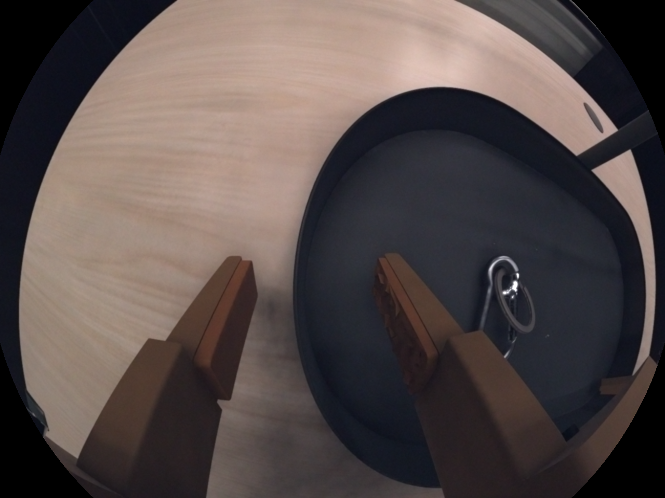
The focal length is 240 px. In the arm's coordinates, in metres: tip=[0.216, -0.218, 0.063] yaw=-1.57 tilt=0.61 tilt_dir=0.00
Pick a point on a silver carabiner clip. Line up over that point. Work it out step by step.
Silver carabiner clip: at (508, 263)
Where the gripper would land: (313, 279)
Error right in the picture ≈ 0.079 m
Error up in the picture ≈ 0.002 m
Picture right, in the arm's axes = (cos(yaw), sin(yaw)) = (cos(-1.57), sin(-1.57)) = (0.001, -1.000)
Picture up, in the arm's axes = (-sin(yaw), cos(yaw)) = (1.000, 0.001)
Move = error right × picture right + error up × picture up = 0.079 × (0.001, -1.000) + 0.002 × (1.000, 0.001) = (0.002, -0.079) m
Target = tip + move = (0.216, -0.218) + (0.002, -0.079) = (0.218, -0.297) m
Length of the move = √(0.002² + (-0.079)²) = 0.079 m
Lined up to begin with (within 0.02 m)? 0.079 ≥ 0.02, so no
